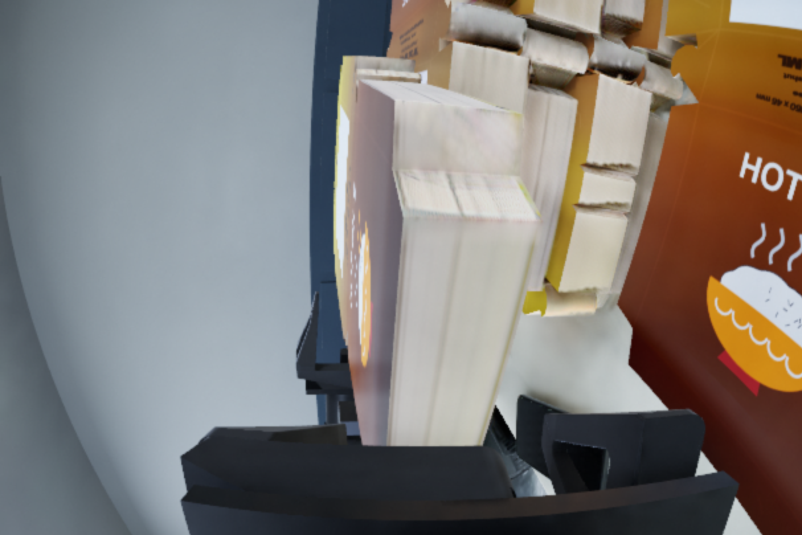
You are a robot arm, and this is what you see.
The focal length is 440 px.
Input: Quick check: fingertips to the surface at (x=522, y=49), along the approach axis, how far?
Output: 7 cm
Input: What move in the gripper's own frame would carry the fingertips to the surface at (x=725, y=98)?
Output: Right 14 cm, up 16 cm, forward 2 cm
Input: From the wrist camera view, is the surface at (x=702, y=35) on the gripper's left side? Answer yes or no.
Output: No
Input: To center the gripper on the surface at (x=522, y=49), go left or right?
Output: Right
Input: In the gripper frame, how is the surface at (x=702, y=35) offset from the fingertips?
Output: Right 14 cm, up 20 cm, forward 3 cm
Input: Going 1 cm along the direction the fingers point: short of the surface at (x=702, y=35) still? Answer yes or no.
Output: Yes
